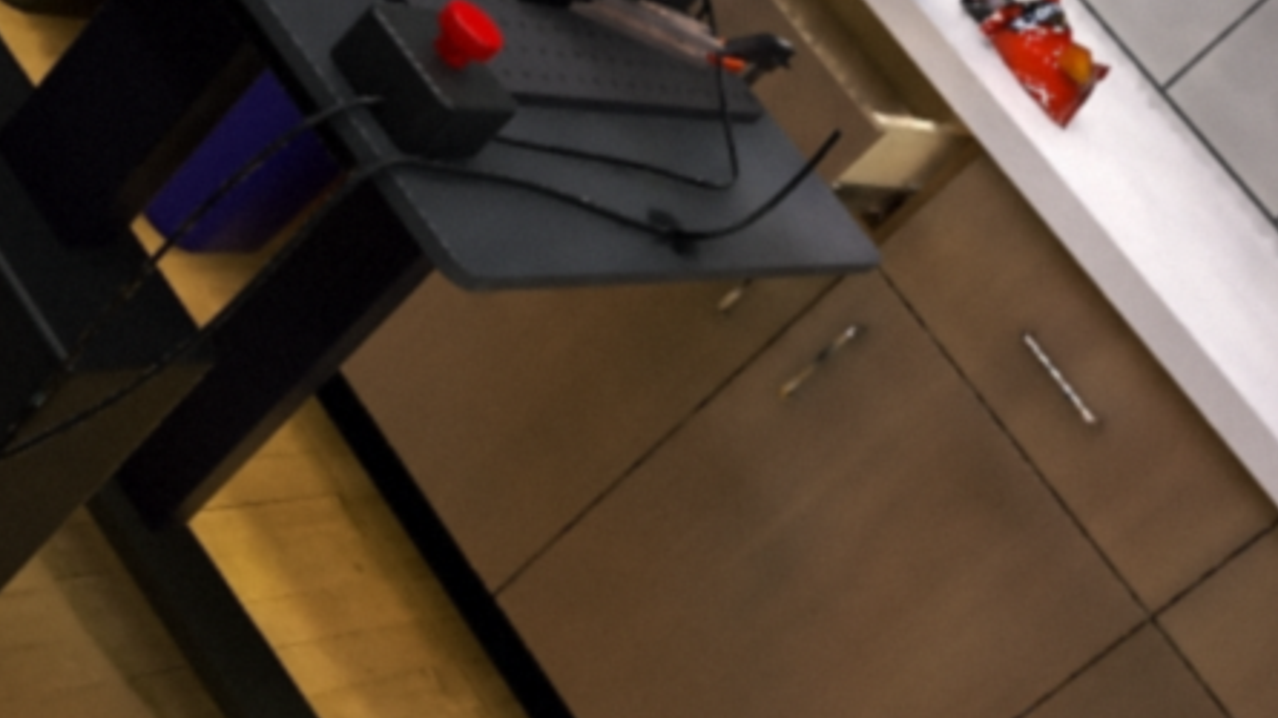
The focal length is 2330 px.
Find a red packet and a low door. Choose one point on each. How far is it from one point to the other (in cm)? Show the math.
Red packet: at (1066, 78), depth: about 223.2 cm
Low door: at (785, 664), depth: about 231.7 cm
Offset in the image plane: about 62.5 cm
Depth offset = 231.7 - 223.2 = 8.5 cm
Distance = sqrt(offset in the image plane^2 + depth offset^2) = sqrt(62.5^2 + 8.5^2) = 63.1 cm
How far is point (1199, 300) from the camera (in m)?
2.150
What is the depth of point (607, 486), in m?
2.419
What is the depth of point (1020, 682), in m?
2.183
